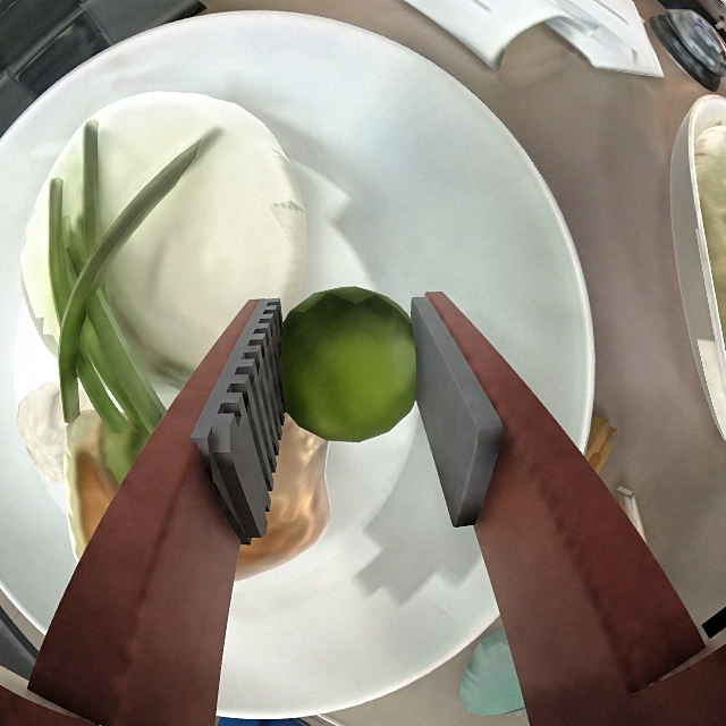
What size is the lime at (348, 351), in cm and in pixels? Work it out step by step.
Physical size ≈ 3.0 cm
Edge pixels: (348, 287), (348, 442)
Apparent size = 442 - 287 = 155 px
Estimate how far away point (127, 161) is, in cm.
7.9
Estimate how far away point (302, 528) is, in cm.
8.8
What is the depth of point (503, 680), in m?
0.116
